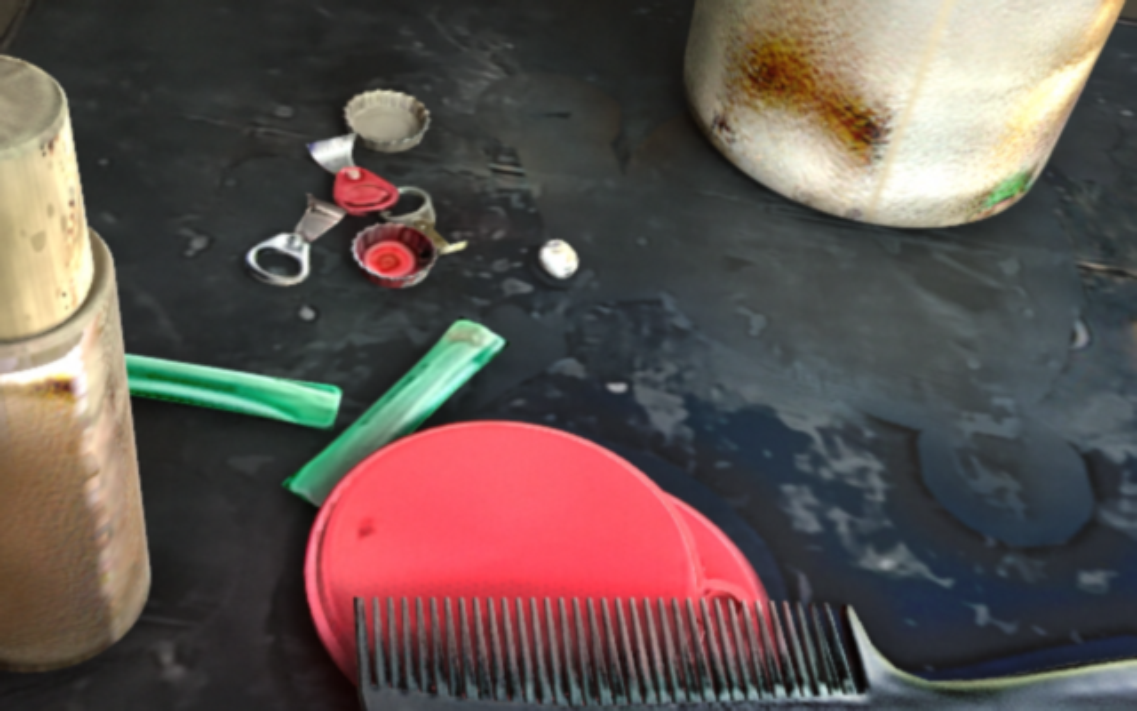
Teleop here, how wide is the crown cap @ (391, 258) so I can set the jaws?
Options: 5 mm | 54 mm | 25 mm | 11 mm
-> 25 mm
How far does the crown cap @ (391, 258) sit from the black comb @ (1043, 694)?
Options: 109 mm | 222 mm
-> 222 mm
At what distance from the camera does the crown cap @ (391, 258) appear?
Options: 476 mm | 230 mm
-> 476 mm
